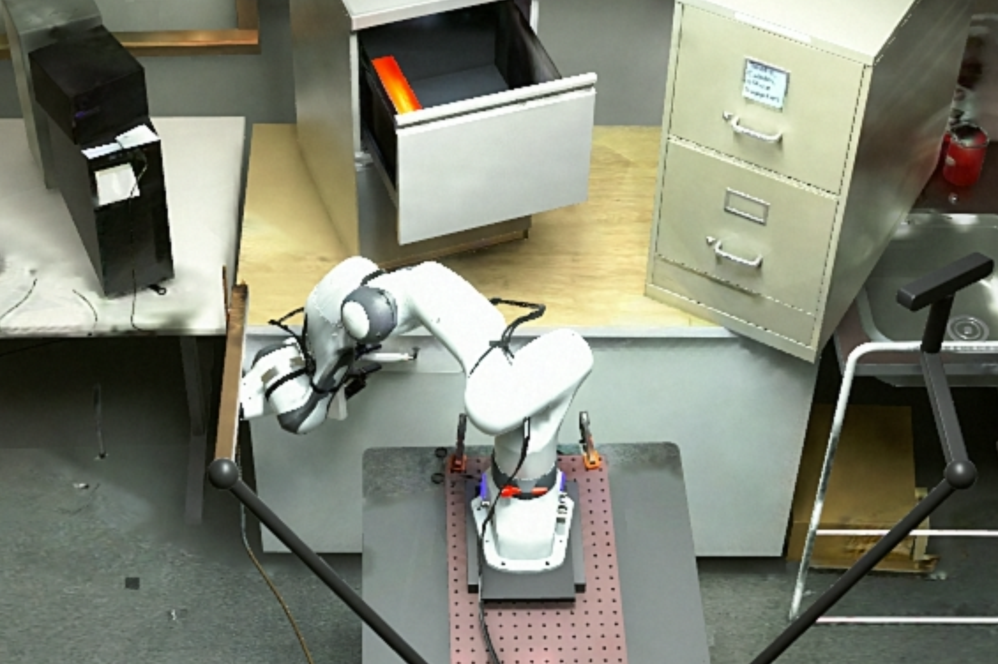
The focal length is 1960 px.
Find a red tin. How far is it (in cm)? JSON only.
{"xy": [967, 173], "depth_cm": 431.0}
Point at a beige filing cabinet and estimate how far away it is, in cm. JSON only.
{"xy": [885, 23], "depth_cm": 346.1}
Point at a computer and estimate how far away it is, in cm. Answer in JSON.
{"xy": [122, 203], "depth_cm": 414.2}
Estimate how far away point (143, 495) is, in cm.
483.5
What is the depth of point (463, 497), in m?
3.658
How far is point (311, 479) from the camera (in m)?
4.392
